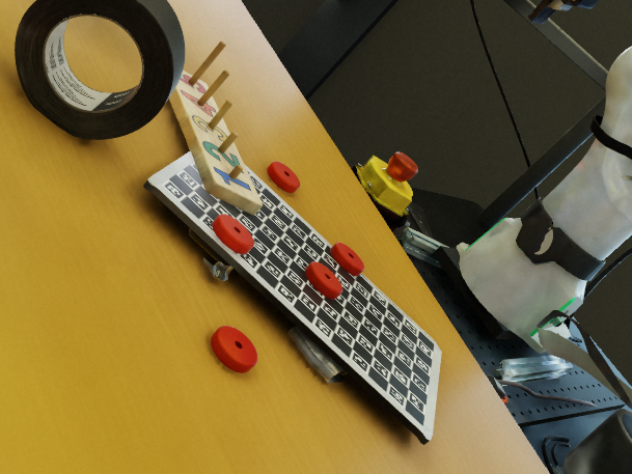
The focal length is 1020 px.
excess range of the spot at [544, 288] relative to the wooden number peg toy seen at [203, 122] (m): 0.37
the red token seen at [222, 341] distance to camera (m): 0.72
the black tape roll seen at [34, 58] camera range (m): 0.77
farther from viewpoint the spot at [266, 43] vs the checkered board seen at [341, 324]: spot at [266, 43]
